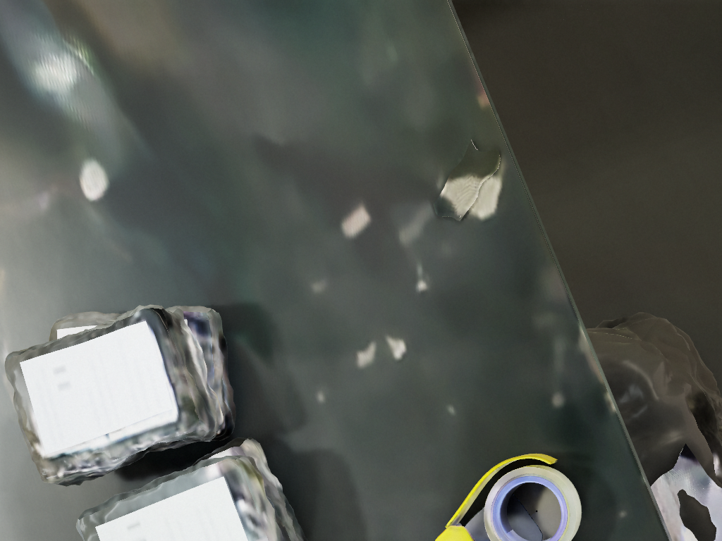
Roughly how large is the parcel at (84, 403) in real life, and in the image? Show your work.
True size: about 19.5 cm
Edge pixels: (19, 426), (205, 362)
Apparent size = sqrt((205 - 19)^2 + (426 - 362)^2) = 197 px
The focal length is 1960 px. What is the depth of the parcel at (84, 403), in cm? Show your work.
Depth = focal length * true size / apparent size = 1960 * 19.5 / 197 = 194.0 cm
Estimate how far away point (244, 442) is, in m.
1.985
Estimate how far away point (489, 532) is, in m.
1.919
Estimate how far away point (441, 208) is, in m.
1.999
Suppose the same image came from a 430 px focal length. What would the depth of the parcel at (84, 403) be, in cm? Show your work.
Depth = focal length * true size / apparent size = 430 * 19.5 / 197 = 42.6 cm
